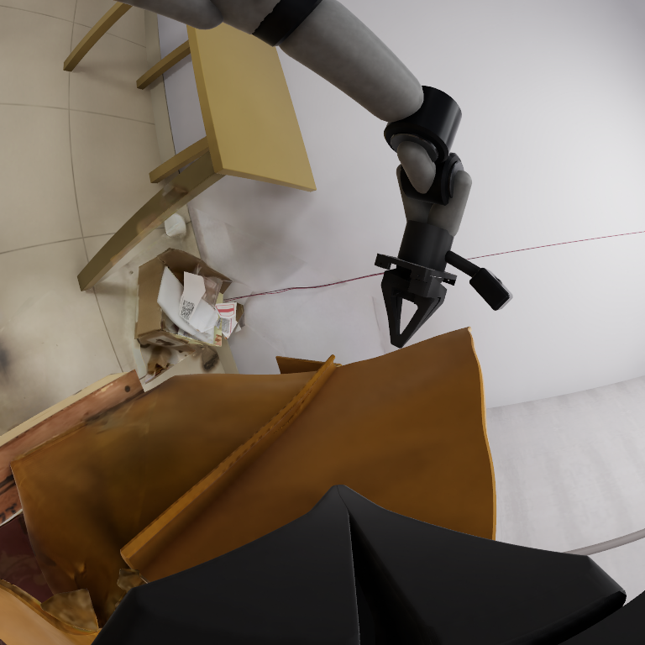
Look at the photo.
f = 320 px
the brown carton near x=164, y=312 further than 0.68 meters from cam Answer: Yes.
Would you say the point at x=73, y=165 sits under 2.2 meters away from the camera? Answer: Yes.
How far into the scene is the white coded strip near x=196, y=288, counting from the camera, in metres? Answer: 1.22 meters.
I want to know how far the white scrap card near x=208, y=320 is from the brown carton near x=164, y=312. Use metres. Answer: 0.28 meters.
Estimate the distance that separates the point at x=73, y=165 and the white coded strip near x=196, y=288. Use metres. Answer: 0.77 meters.
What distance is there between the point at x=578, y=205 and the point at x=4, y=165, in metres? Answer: 2.11 meters.
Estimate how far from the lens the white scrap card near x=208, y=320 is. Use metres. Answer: 1.29 meters.
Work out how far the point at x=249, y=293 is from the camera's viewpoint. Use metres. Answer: 1.46 meters.
